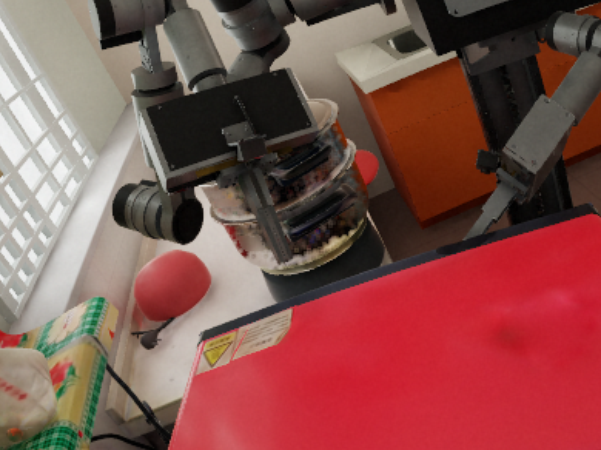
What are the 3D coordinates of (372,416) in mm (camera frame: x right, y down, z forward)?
(55, 142, 429)

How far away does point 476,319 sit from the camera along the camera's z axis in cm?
47.8

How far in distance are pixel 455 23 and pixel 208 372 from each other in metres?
0.553

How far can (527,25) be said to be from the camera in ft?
2.565

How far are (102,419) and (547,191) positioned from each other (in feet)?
3.320

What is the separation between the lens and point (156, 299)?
4.172 ft

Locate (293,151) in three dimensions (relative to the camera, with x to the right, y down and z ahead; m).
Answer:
(-0.007, -0.075, 0.612)

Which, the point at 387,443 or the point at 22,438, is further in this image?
the point at 22,438

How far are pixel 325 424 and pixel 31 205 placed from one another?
1173mm

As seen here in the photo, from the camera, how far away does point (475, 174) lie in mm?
2419

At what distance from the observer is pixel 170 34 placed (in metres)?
0.602

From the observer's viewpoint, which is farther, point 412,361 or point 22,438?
point 22,438

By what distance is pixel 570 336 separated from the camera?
42.0 centimetres

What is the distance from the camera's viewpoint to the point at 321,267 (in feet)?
3.527

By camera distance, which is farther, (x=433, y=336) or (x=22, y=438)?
(x=22, y=438)

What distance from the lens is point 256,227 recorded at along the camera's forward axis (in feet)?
3.343

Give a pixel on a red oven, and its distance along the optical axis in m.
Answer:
(517, 435), 0.361 m

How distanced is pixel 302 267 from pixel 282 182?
193 millimetres
